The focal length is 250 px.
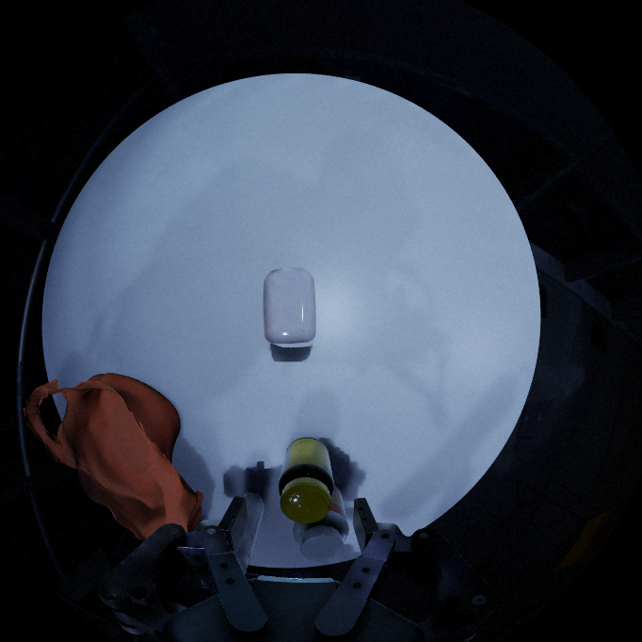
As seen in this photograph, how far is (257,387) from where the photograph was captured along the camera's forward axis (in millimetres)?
271

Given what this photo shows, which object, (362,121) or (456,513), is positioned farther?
(456,513)

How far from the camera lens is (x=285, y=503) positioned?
155 millimetres

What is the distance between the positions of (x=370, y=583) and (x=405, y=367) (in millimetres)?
247

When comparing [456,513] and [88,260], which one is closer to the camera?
[88,260]

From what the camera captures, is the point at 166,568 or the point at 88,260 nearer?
the point at 166,568

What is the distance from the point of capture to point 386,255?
0.30 m

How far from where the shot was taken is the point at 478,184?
0.33 m

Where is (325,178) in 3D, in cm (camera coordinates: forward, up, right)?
(31.0, 19.8, 0.8)

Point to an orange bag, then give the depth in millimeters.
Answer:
(98,442), 227 millimeters

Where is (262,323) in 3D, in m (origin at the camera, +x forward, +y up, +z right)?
(0.281, -0.002, -0.067)

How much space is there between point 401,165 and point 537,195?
3.983 feet

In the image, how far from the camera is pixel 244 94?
336mm

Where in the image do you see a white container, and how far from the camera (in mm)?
(287, 319), 186 mm

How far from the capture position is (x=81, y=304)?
0.27 meters

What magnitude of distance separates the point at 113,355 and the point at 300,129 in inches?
17.54

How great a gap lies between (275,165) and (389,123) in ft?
0.73

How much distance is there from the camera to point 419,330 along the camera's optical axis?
28.8 centimetres

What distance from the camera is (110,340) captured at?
26.8 cm
